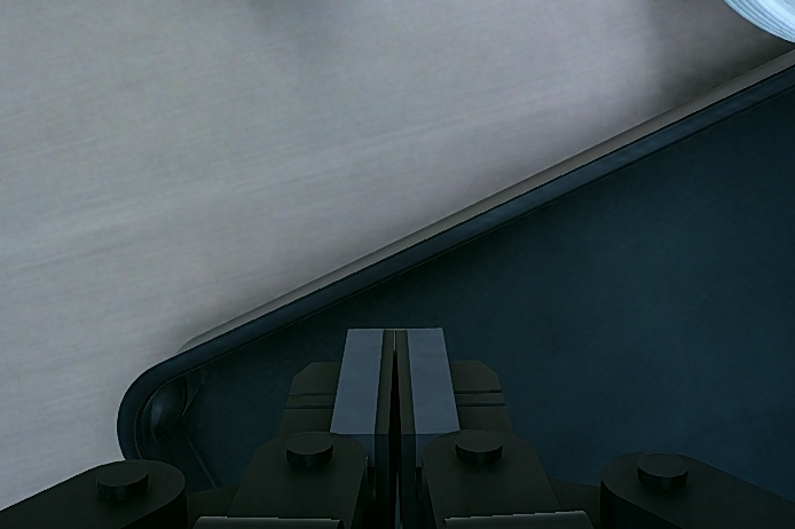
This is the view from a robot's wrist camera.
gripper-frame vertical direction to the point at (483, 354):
down
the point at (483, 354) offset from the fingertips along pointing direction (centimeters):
14
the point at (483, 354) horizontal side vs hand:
right
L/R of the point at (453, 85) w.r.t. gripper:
right
